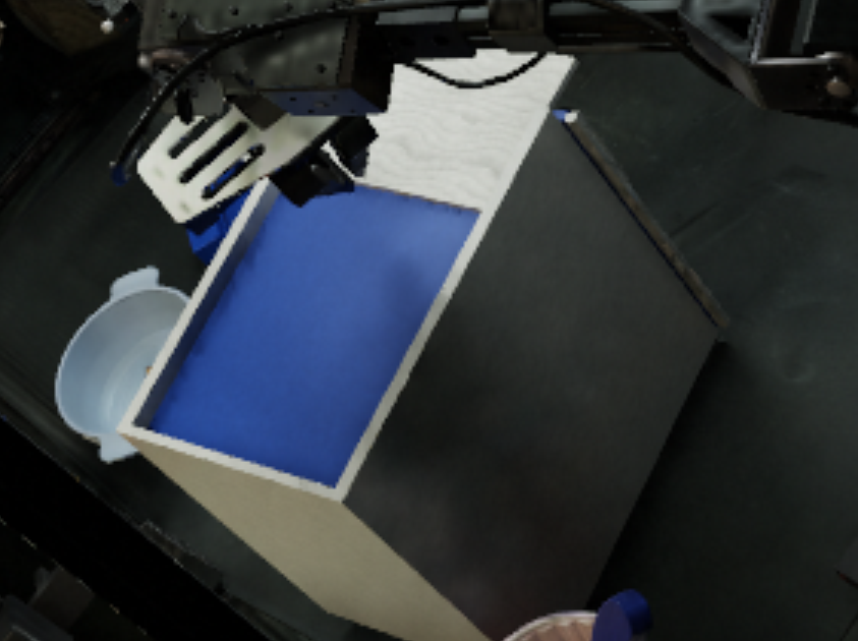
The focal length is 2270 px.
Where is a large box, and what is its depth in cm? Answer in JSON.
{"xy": [422, 492], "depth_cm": 117.0}
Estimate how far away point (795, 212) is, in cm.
138.5
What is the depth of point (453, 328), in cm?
116.5
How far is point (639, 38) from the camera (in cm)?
88.6
